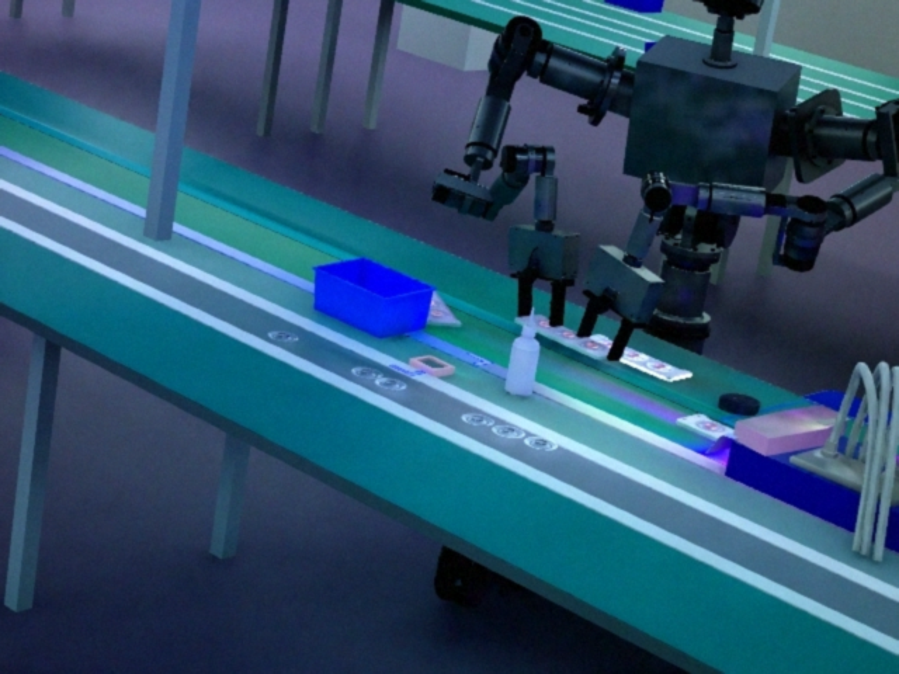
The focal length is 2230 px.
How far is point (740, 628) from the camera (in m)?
3.061
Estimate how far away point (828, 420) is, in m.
3.684
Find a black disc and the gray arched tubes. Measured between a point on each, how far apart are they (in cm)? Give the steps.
Black disc: at (750, 407), depth ≈ 393.8 cm
Gray arched tubes: at (885, 385), depth ≈ 337.6 cm
Offset in the image plane ≈ 13.8 cm
Depth offset = 393.8 - 337.6 = 56.2 cm
Distance = √(offset in the image plane² + depth offset²) = √(13.8² + 56.2²) = 57.9 cm
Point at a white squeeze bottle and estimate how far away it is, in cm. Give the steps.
Pixel: (527, 360)
Edge pixels: (517, 395), (529, 328)
Size in the image = √((529 - 517)² + (395 - 328)²) = 68 px
Actual size ≈ 11.9 cm
Distance = focal length · actual size / size in the image = 2230 · 11.9 / 68 = 390.2 cm
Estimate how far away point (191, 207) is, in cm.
467.0
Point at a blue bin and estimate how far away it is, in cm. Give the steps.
Pixel: (375, 294)
Edge pixels: (314, 273), (426, 321)
Size in the image = √((426 - 314)² + (321 - 273)²) = 122 px
Actual size ≈ 22.3 cm
Distance = focal length · actual size / size in the image = 2230 · 22.3 / 122 = 407.6 cm
